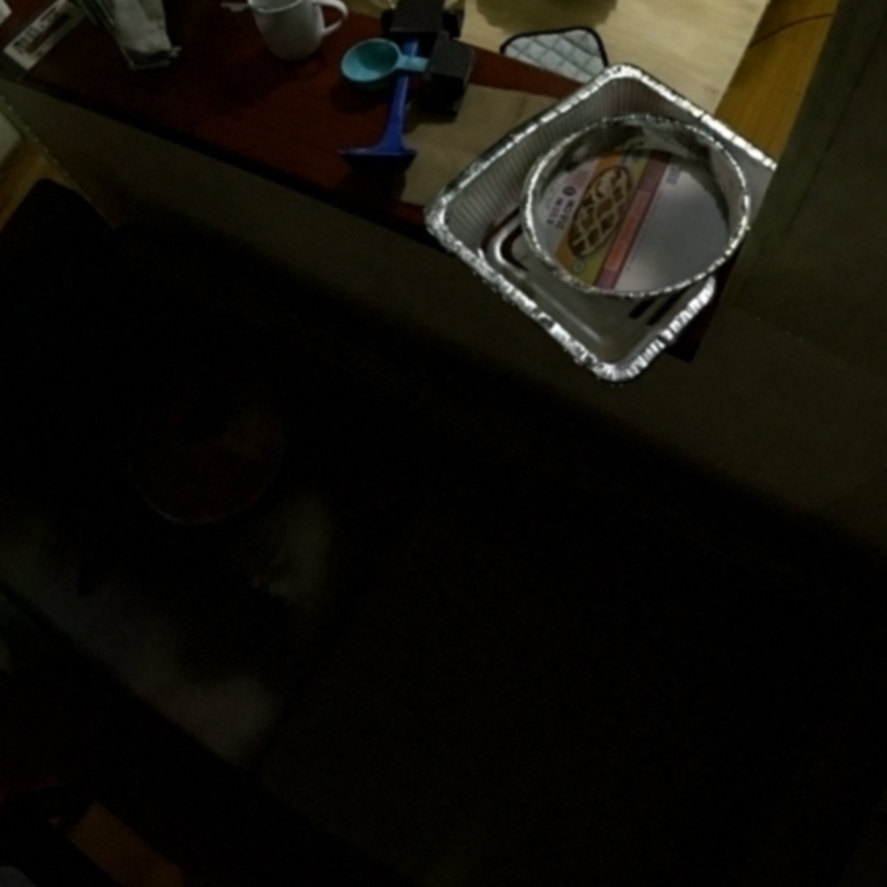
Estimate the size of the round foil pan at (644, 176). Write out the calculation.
Physical size ~ 23.0 cm
Opposite edges: (520, 206), (750, 206)
Apparent size = 750 - 520 = 230 px
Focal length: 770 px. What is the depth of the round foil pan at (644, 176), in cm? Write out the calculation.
Distance = focal length * physical size / apparent size = 770 * 23.0 / 230 = 77.0 cm
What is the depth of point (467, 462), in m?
1.359
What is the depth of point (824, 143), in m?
0.484
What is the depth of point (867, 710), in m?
0.968
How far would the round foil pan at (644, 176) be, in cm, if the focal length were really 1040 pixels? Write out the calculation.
Distance = focal length * physical size / apparent size = 1040 * 23.0 / 230 = 104.0 cm
